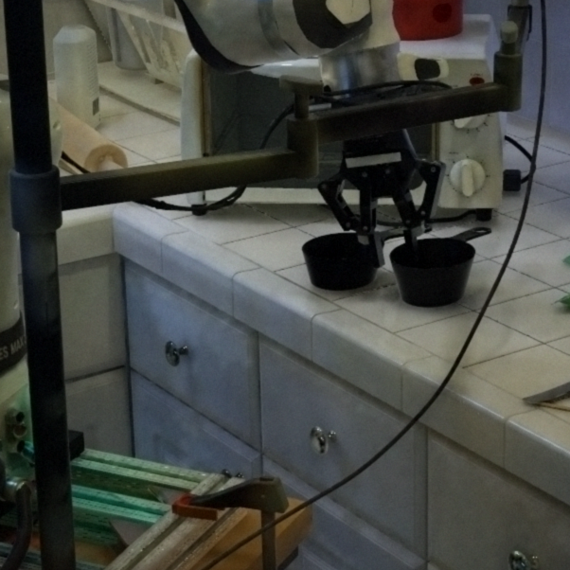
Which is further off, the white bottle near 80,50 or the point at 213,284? the white bottle near 80,50
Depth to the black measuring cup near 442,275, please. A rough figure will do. approximately 2.0 m
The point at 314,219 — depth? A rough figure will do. approximately 2.3 m
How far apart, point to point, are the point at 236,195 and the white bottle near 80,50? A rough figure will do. approximately 0.8 m
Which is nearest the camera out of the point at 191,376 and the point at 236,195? the point at 236,195
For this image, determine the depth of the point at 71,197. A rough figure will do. approximately 1.5 m
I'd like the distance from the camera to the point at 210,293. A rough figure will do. approximately 2.2 m
